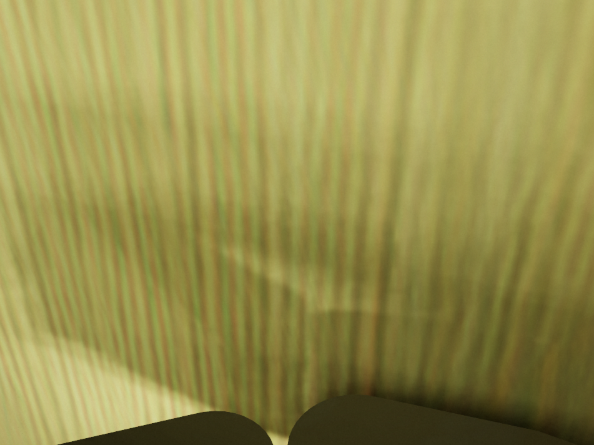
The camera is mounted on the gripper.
### In the actual world, the surface at (321, 413) is how far from the surface at (353, 415)?
Roughly 6 millimeters

### Checking: how far is the surface at (333, 420) from my camera right now?
Roughly 112 millimeters

### So how far away from us is the surface at (353, 415) in this picture?
Roughly 112 millimeters

### Tell me the distance between the surface at (190, 442) and the surface at (333, 420).
Roughly 26 millimeters

